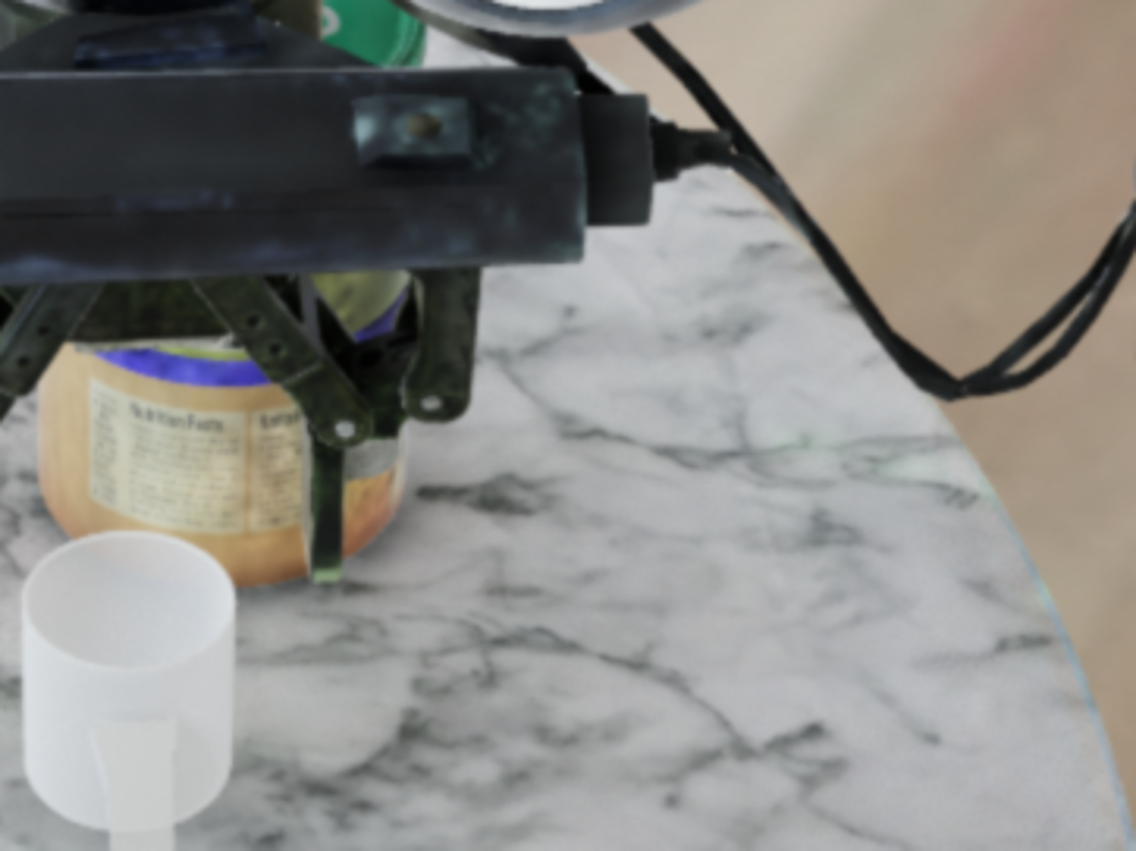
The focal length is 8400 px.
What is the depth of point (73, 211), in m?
1.618
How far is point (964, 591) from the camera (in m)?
1.885
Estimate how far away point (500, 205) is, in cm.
162.6
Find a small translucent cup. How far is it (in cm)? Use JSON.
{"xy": [108, 698], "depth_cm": 178.5}
